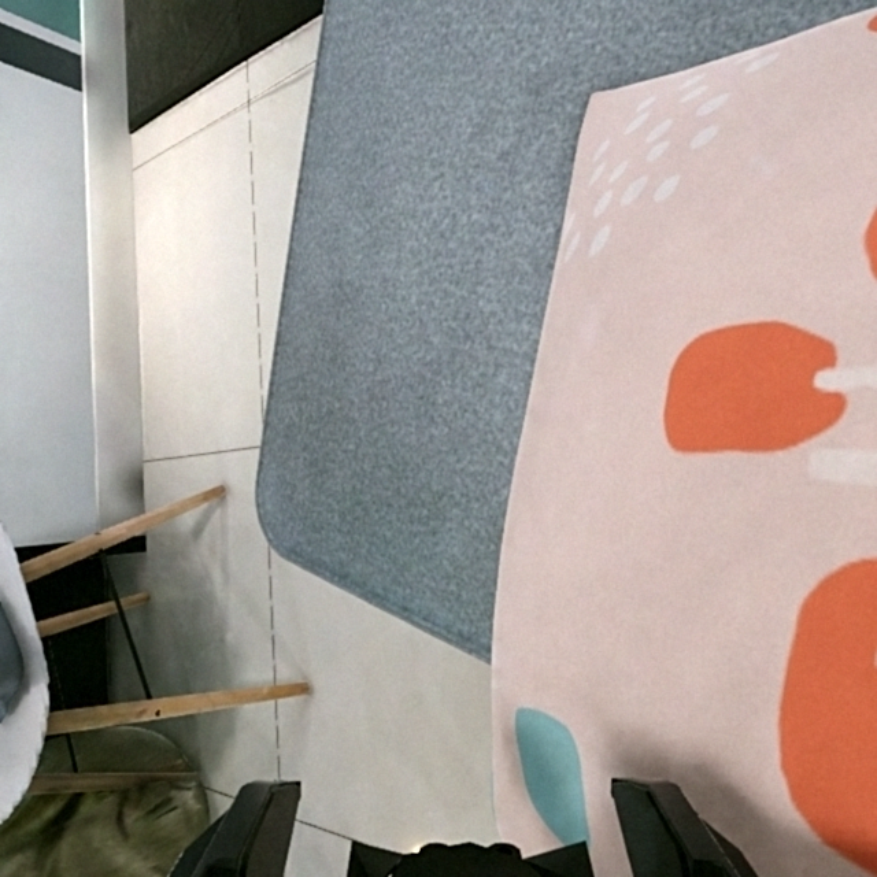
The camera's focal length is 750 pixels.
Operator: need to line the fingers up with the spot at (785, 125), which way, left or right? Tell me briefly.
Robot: Confirmed: right.
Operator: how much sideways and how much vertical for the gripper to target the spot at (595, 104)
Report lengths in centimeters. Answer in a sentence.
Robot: Translate 9 centimetres to the right and 27 centimetres up.
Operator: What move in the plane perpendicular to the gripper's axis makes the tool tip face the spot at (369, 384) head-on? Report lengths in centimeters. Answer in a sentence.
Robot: Move 6 centimetres to the left and 12 centimetres up to align with the spot at (369, 384).
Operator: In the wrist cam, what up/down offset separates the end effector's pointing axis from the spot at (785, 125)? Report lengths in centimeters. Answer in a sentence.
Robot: Moving 19 centimetres up aligns it.
